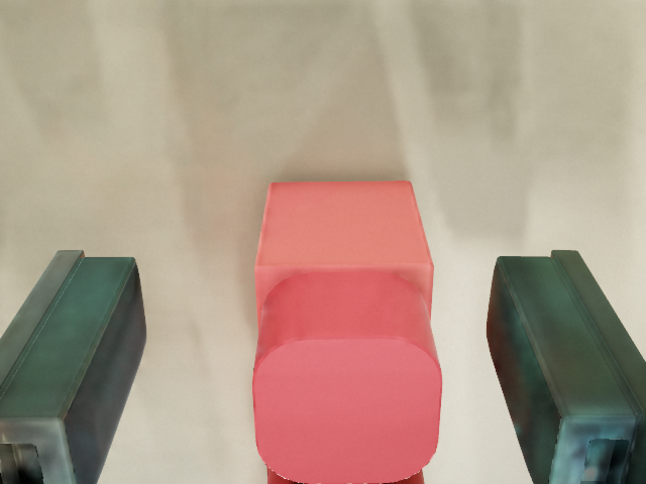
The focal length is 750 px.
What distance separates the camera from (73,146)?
15.9cm

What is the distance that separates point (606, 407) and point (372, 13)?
0.283 ft

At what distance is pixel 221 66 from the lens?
5.97 inches

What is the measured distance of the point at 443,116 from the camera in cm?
15.6

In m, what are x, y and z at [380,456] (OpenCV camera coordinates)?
(0.009, 0.035, 0.121)

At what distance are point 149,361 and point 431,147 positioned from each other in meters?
0.086

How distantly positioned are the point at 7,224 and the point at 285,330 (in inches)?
3.39

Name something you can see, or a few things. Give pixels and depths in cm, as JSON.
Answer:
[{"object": "red block", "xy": [356, 301], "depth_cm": 11.9}]

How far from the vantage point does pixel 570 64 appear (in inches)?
5.95

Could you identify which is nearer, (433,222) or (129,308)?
(129,308)

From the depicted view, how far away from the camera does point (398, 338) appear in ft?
0.363

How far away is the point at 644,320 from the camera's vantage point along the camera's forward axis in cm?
17.8

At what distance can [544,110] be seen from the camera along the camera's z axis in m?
0.155

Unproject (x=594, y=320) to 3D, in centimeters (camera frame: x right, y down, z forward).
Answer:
(4.4, 1.3, 12.1)

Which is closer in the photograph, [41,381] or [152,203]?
[41,381]

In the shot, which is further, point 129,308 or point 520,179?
point 520,179

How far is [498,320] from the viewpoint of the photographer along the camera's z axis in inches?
5.17

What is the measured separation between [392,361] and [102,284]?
0.053 metres
